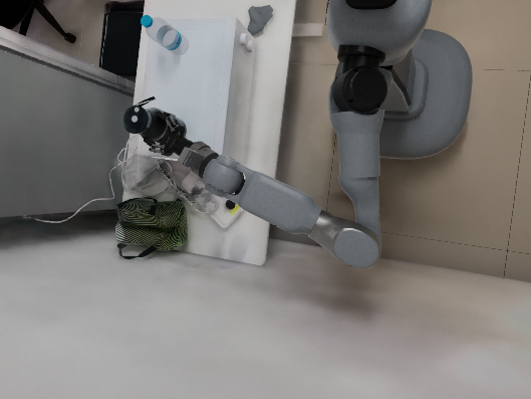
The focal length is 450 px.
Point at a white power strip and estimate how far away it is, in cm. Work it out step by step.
Pixel: (223, 216)
Edges: (185, 177), (234, 220)
Span in pixels = √((234 − 185)² + (220 − 177)²) = 65 px
Actual span ≈ 24.5 cm
Distance from the camera = focal length × actual span ÷ span in pixels = 450 × 24.5 ÷ 65 = 169.6 cm
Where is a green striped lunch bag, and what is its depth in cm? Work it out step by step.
Pixel: (163, 229)
Edges: (115, 231), (187, 220)
Span in pixels = √((187 − 115)² + (231 − 220)²) = 73 px
Actual span ≈ 26.8 cm
Distance from the camera = focal length × actual span ÷ span in pixels = 450 × 26.8 ÷ 73 = 165.2 cm
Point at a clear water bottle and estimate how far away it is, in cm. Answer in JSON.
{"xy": [162, 37], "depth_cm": 128.2}
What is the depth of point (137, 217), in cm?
159.7
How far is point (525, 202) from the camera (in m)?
1.97
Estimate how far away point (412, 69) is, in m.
1.66
